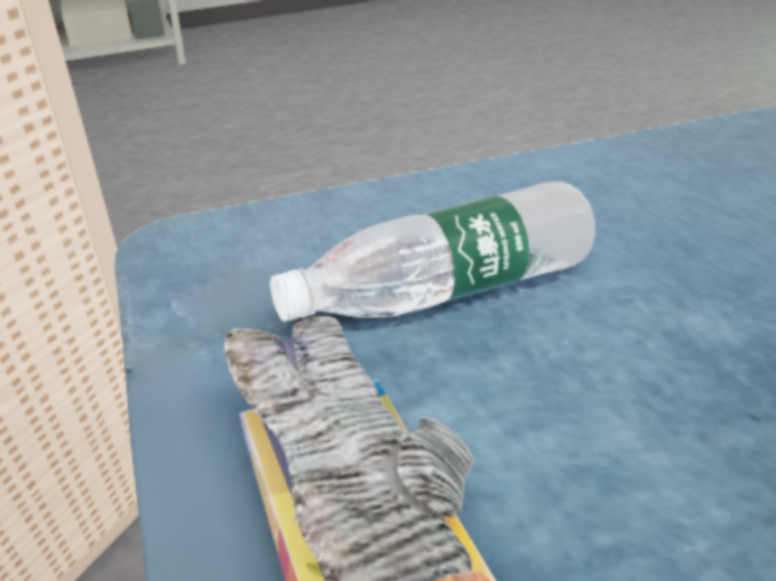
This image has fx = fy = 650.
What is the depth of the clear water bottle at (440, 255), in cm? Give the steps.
True size ≈ 20.5 cm
Opposite edges: (308, 291), (592, 214)
Size in the image = √((592 − 308)² + (291 − 214)²) = 294 px
Depth = focal length × true size / size in the image = 650 × 20.5 / 294 = 45.3 cm
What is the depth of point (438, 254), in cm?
42.6
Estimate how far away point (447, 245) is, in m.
0.430
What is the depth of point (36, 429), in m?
0.888
